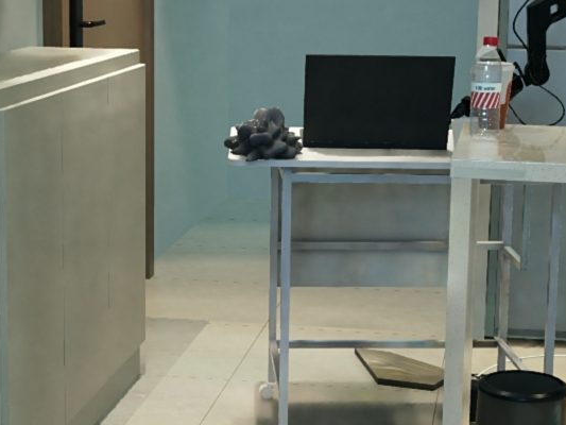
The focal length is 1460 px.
From the lens, the surface at (x=78, y=91) is about 3.5 meters away.
In camera coordinates, the flat angular board at pixel (x=384, y=374) has a depth of 4.2 meters.
In camera coordinates, the desk at pixel (x=357, y=236) has a depth of 4.0 meters.
The distance between the camera and the laptop at pixel (x=333, y=105) comes out to 3.5 meters.
The vector from the clear water bottle at pixel (x=487, y=83) to the desk at pixel (x=357, y=236) has a length of 1.0 meters.
The z-distance from the camera to the surface at (x=141, y=244) is 4.2 meters.
